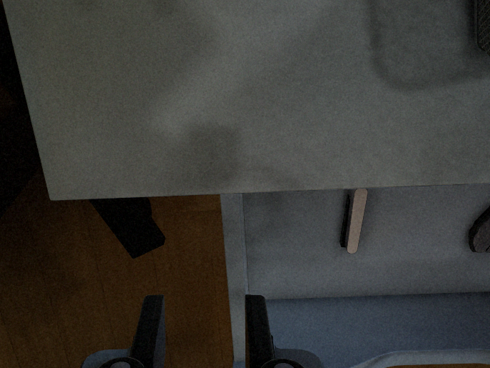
Would the gripper still be short of the folding knife at (351, 234) after advancing 20 centimetres in the direction it points? Return JSON. Answer: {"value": true}
The folding knife at (351, 234) is on the left or the right of the end effector? Return JSON. Answer: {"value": "right"}
how far ahead of the gripper tips is the surface at (325, 294) along its axis
(in centimetres) A rough figure will do. Return JSON. Answer: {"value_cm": 29}
How much left-right adjustment before the fingers are lined up with the surface at (247, 259) in centimetres? A rough figure will do. Return JSON. Count right as positive. Answer: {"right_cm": 3}
In 3D, how far are the fingertips from the surface at (230, 299) in centimetres? A rough figure will do. Return JSON. Answer: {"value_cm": 23}
How far ahead of the fingertips is the surface at (247, 259), measured along the gripper's pointing direction in centimetres? A rough figure will do. Return JSON. Answer: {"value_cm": 28}
